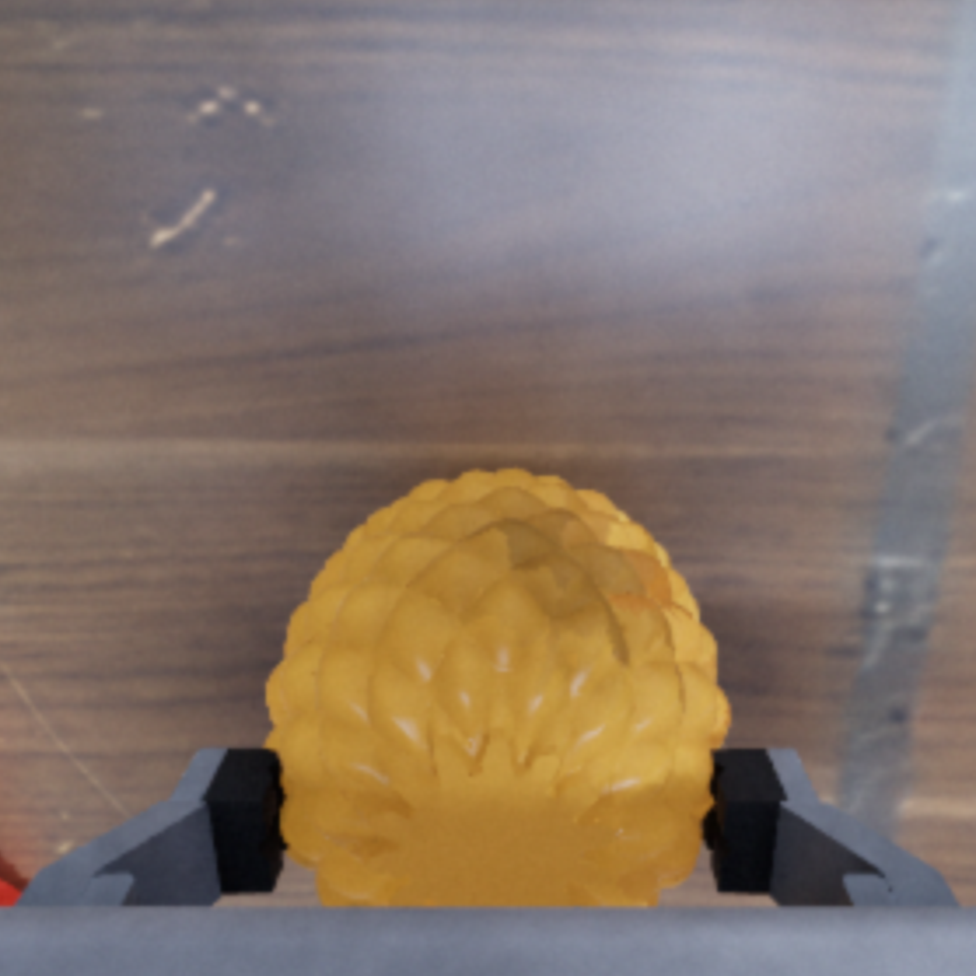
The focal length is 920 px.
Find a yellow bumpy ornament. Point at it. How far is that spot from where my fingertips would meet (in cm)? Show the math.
Where the fingertips would meet: pixel (498, 781), depth ~ 16.1 cm
Yellow bumpy ornament: pixel (449, 739), depth ~ 13.4 cm
Ahead = object depth - fingertip depth = 13.4 - 16.1 = -2.7 cm
Right of the fingertips ~ -0.6 cm
Down from the fingertips ~ -1.2 cm
Straight-line distance = sqrt(ahead**2 + right**2 + down**2) = sqrt((-2.7)**2 + (-0.6)**2 + (-1.2)**2) = 3.0 cm
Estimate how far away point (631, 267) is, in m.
0.23
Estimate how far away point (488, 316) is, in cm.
23.4
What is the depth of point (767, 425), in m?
0.24
